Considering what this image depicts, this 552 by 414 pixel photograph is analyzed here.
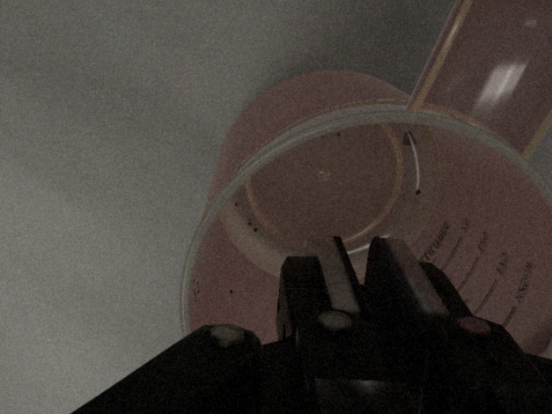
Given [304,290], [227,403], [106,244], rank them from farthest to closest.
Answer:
[106,244]
[304,290]
[227,403]

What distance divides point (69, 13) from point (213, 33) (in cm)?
4.2

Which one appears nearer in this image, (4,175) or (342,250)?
(342,250)

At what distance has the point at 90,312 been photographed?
0.254 m

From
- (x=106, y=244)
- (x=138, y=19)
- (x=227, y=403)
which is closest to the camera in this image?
(x=227, y=403)

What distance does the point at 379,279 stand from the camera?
0.159m

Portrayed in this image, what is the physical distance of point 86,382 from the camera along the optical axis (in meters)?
0.264

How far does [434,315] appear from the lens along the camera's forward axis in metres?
0.135

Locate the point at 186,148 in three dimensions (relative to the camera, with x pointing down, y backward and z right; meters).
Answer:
(-0.018, -0.236, -0.028)

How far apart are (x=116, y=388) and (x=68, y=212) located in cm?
14.5

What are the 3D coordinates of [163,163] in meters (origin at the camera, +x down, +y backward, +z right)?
(-0.014, -0.237, -0.035)

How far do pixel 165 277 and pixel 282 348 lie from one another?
129mm

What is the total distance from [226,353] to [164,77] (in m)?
0.130

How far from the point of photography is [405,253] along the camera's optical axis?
15.9cm

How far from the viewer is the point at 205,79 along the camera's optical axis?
8.99 inches

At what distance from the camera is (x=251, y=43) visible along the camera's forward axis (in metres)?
0.226

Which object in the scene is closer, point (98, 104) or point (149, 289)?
point (98, 104)

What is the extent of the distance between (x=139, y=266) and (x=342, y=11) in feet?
0.336

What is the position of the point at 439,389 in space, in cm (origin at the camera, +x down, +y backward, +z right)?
(3.0, -12.8, 2.7)

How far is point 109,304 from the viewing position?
25.3cm

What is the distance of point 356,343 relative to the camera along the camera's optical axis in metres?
0.121

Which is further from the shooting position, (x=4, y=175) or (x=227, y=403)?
(x=4, y=175)
